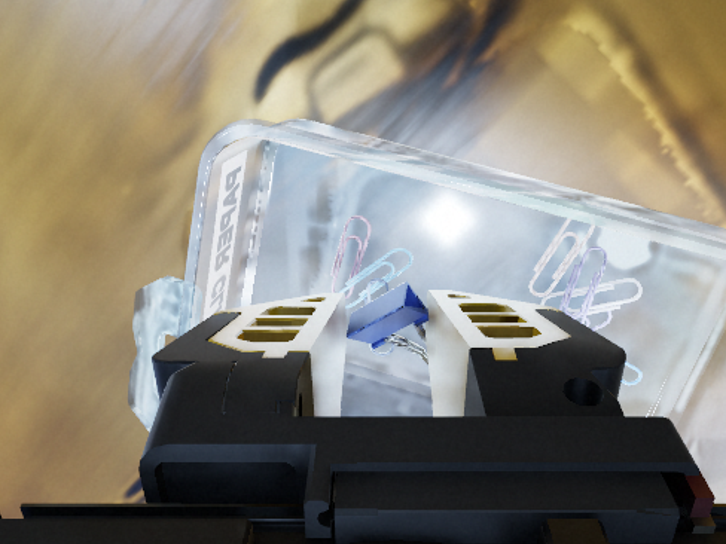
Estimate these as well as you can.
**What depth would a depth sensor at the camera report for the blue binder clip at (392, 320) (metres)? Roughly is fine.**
Approximately 0.17 metres

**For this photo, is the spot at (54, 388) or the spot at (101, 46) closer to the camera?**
The spot at (101, 46)

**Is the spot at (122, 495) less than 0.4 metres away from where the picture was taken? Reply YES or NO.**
YES

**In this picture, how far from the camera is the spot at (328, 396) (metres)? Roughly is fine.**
Approximately 0.14 metres

